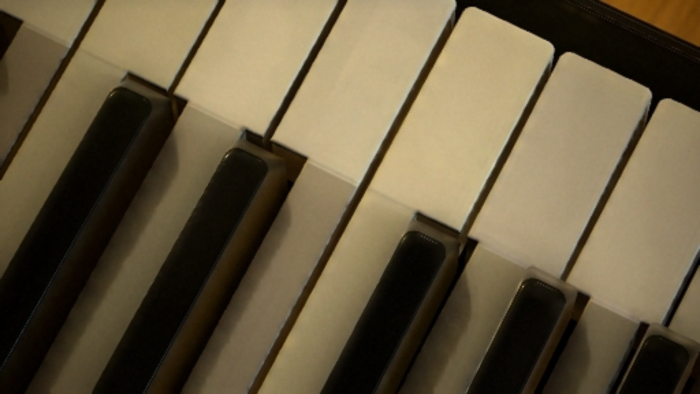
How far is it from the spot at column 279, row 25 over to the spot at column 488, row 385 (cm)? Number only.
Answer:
9.5
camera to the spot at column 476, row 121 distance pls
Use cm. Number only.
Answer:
59.0
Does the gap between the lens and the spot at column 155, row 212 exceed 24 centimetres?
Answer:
yes
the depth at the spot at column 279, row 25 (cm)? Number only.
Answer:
59.8
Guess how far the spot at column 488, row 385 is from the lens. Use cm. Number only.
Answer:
56.2
